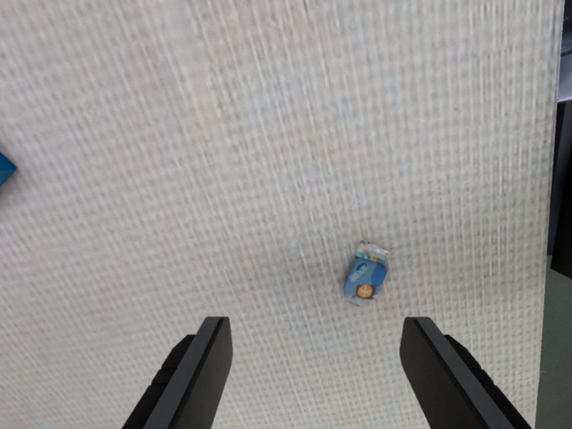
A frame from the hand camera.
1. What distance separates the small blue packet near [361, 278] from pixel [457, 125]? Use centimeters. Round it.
It comes to 16 cm.
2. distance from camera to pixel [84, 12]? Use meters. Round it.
0.16 m from the camera.
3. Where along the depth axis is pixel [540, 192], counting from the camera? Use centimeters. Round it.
It's 17 cm away.
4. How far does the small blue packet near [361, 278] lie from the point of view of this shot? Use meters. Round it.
Estimated at 0.20 m.
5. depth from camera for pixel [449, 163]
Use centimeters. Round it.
Estimated at 17 cm.
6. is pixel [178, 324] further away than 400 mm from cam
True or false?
false
